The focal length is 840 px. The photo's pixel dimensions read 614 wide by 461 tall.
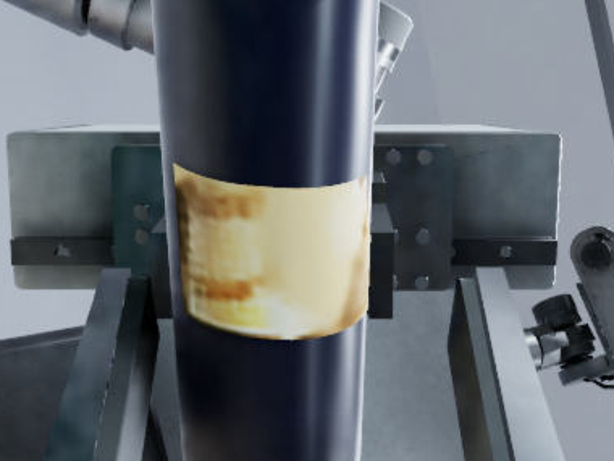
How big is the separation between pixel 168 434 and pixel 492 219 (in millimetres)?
323

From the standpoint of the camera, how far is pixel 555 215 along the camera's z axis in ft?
0.76

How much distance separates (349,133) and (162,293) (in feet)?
0.19

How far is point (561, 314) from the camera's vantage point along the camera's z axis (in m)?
0.72

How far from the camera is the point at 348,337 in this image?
11.2cm

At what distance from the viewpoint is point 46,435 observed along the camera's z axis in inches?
19.15

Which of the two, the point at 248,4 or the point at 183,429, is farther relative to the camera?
the point at 183,429

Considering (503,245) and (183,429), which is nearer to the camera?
(183,429)

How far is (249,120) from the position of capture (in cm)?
9.5

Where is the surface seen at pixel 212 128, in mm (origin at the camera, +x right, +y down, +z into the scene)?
(-11, -12, 97)

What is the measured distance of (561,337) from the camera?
714 millimetres

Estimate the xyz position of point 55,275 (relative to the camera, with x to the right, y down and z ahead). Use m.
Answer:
(-0.070, 0.013, 0.233)

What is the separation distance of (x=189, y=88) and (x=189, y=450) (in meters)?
0.05

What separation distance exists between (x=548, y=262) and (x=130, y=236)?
112 mm

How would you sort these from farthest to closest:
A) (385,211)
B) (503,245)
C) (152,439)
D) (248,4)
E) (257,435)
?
(152,439) > (503,245) > (385,211) > (257,435) > (248,4)

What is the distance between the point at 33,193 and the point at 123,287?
0.12 meters

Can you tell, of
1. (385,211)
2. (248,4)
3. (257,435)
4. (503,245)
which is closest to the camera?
(248,4)

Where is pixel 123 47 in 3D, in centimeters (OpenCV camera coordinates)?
(-9.7, -9.7, 44.6)

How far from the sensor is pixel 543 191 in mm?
230

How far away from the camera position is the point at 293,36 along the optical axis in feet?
0.30

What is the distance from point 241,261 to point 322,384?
22 millimetres

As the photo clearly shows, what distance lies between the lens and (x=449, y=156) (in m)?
0.21

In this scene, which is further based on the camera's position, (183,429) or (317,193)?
(183,429)
